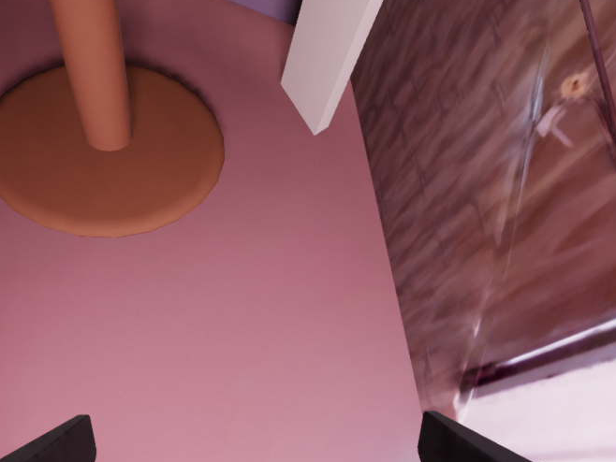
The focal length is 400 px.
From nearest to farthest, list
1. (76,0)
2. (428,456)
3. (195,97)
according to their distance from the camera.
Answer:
(428,456)
(76,0)
(195,97)

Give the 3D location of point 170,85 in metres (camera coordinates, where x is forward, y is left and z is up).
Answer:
(1.139, 0.405, 0.409)

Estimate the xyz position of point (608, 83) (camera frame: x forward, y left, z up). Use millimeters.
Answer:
(502, -313, 153)

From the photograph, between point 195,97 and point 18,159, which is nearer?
point 18,159

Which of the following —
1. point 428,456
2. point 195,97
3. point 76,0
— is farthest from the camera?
point 195,97

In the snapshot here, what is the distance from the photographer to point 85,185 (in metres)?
0.879

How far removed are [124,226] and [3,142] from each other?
1.201 feet

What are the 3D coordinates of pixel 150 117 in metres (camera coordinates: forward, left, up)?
(1.052, 0.434, 0.301)

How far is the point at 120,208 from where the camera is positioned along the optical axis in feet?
2.869

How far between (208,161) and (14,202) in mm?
459

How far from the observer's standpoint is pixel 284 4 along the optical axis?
1483 millimetres

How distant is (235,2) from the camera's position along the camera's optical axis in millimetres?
1510

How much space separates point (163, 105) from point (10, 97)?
1.239 feet

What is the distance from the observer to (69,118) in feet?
3.187

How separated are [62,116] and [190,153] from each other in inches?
13.21

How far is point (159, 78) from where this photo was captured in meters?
1.142

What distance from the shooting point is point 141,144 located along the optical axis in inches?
39.12

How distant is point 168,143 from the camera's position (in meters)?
1.020

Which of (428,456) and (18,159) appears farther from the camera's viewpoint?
(18,159)

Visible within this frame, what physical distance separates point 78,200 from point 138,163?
175mm

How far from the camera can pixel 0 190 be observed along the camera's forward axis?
2.674 ft

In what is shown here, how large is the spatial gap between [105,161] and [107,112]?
4.86 inches
